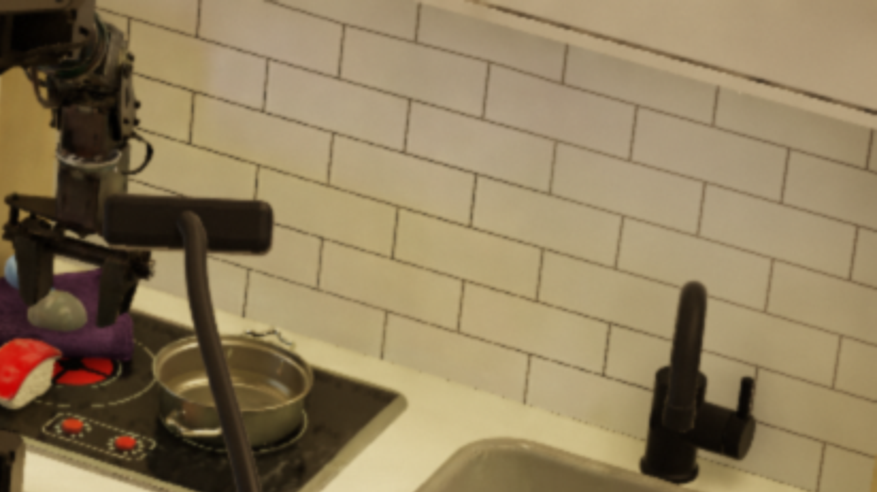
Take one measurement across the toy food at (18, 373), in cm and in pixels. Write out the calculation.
Physical size ≈ 4.6 cm
Edge pixels: (2, 406), (34, 341)
Apparent size = √((34 - 2)² + (406 - 341)²) = 72 px
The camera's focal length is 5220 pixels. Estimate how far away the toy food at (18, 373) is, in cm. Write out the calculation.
Distance from the camera = focal length × physical size / apparent size = 5220 × 4.6 / 72 = 333.5 cm
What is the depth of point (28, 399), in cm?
321.5
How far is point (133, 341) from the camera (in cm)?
327.2
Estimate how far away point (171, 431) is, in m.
3.20
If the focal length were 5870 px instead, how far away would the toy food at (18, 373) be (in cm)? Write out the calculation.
Distance from the camera = focal length × physical size / apparent size = 5870 × 4.6 / 72 = 375.0 cm
